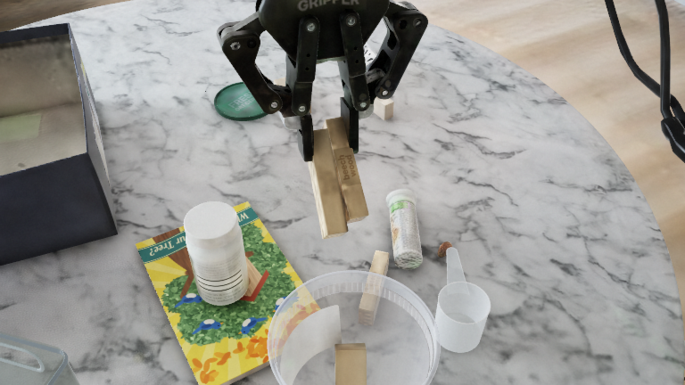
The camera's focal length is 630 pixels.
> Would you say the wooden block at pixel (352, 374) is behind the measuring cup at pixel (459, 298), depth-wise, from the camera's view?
No
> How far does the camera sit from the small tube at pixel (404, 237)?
638 mm
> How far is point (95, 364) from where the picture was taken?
562 mm
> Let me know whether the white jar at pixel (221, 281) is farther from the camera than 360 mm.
Yes
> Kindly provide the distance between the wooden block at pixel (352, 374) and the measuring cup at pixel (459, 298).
146 mm
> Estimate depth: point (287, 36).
384 mm
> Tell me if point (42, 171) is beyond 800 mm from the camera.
No
